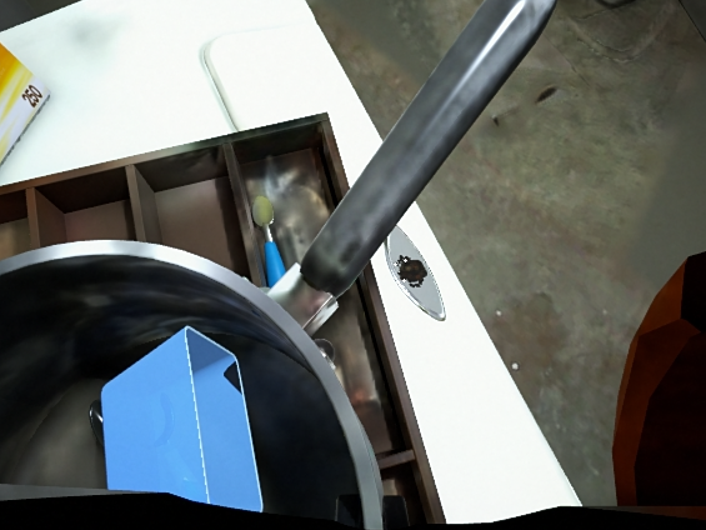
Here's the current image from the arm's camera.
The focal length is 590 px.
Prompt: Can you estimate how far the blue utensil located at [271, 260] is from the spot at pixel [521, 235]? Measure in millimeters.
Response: 1075 mm

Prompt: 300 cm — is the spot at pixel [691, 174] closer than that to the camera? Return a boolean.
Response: true

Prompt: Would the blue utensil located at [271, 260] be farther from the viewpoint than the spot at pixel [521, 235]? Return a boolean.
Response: false

